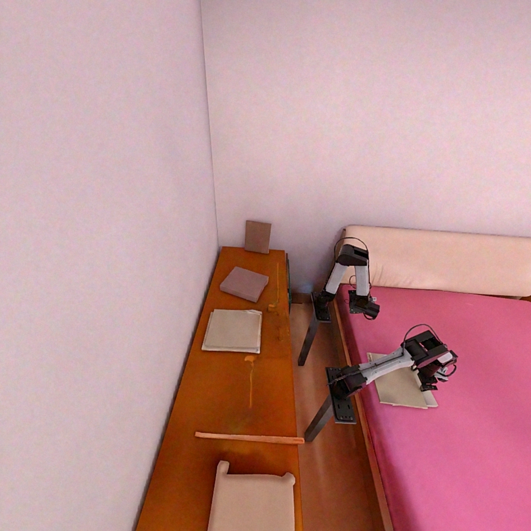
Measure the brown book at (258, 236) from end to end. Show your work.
Physical size ≈ 18.6 cm
Edge pixels: (245, 235), (270, 238)
Size in pixels = √((270 - 245)² + (238 - 235)²) = 25 px
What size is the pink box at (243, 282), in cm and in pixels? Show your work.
Physical size ≈ 24.9 cm
Edge pixels: (226, 277), (262, 289)
Size in pixels = √((262 - 226)² + (289 - 277)²) = 38 px
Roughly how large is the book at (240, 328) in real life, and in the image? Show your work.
Physical size ≈ 26.3 cm
Edge pixels: (209, 327), (260, 329)
Size in pixels = √((260 - 209)² + (329 - 327)²) = 51 px
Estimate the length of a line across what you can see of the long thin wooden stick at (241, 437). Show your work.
Physical size ≈ 40.4 cm
Edge pixels: (195, 434), (304, 441)
Size in pixels = √((304 - 195)² + (441 - 434)²) = 109 px
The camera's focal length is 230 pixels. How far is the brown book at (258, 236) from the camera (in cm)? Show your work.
Depth = focal length · physical size / size in pixels = 230 · 18.6 / 25 = 171.1 cm
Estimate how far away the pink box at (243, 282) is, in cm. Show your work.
Depth = focal length · physical size / size in pixels = 230 · 24.9 / 38 = 150.7 cm
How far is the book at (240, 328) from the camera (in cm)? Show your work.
Depth = focal length · physical size / size in pixels = 230 · 26.3 / 51 = 118.6 cm
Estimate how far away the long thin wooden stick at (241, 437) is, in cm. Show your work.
Depth = focal length · physical size / size in pixels = 230 · 40.4 / 109 = 85.2 cm
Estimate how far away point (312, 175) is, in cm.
142.3
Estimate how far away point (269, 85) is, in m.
1.143
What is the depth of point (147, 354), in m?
0.691
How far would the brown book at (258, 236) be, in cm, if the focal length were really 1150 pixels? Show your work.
Depth = focal length · physical size / size in pixels = 1150 · 18.6 / 25 = 855.6 cm
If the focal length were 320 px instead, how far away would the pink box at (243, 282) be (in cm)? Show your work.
Depth = focal length · physical size / size in pixels = 320 · 24.9 / 38 = 209.7 cm
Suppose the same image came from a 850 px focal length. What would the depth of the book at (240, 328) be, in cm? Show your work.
Depth = focal length · physical size / size in pixels = 850 · 26.3 / 51 = 438.3 cm
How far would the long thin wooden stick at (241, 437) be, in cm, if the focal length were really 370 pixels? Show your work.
Depth = focal length · physical size / size in pixels = 370 · 40.4 / 109 = 137.1 cm
